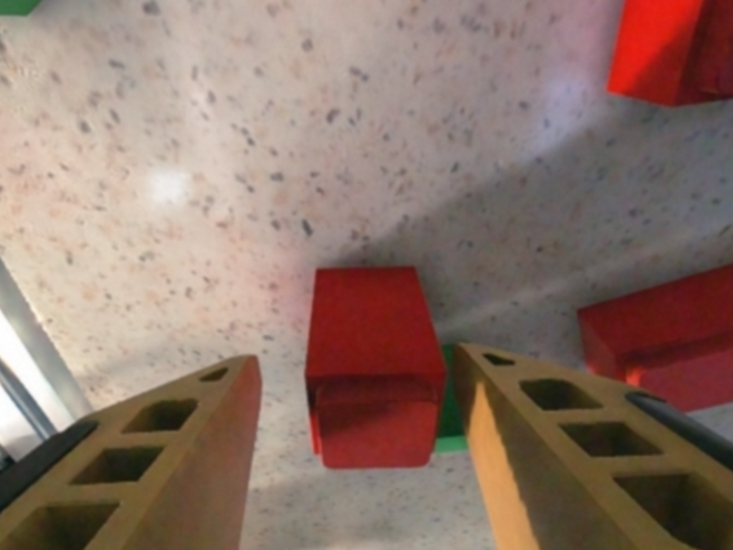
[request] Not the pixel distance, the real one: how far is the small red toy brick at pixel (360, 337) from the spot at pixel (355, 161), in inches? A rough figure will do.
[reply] roughly 2 in
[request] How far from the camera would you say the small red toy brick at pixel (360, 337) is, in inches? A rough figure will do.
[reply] roughly 4 in
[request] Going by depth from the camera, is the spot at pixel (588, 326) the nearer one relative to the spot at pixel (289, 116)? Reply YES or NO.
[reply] NO
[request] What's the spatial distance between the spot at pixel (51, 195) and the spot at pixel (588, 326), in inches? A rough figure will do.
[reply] roughly 7 in
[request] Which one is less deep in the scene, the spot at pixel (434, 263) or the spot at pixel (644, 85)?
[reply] the spot at pixel (644, 85)
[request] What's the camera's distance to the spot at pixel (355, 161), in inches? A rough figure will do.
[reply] roughly 4 in
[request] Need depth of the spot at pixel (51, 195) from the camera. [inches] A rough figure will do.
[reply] roughly 3 in
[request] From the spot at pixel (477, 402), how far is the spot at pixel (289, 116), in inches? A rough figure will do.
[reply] roughly 3 in
